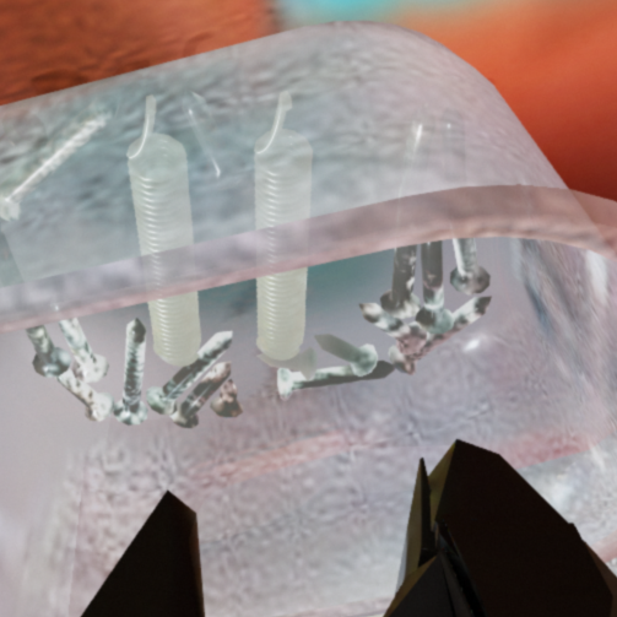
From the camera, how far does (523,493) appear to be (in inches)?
3.78

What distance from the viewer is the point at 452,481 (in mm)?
97

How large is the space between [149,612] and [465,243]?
90 millimetres

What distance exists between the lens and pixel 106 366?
191 mm

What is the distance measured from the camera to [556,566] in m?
0.089

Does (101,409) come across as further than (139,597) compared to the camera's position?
Yes

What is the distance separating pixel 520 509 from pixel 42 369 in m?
0.114

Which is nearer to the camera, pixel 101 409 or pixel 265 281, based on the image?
pixel 265 281

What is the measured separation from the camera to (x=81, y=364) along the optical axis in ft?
0.618

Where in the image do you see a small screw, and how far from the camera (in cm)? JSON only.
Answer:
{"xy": [193, 399], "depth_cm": 20.5}

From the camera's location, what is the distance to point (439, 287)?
183 mm

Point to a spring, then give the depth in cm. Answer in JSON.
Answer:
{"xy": [272, 291], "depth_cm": 17.3}

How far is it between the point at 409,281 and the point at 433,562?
92mm

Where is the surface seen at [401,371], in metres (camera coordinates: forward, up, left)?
(0.201, -0.012, -0.018)

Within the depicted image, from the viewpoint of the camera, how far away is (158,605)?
0.104 m

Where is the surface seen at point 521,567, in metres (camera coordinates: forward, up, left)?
(0.088, -0.021, -0.018)

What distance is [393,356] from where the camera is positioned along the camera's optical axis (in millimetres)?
201

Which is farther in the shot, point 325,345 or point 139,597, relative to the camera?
point 325,345
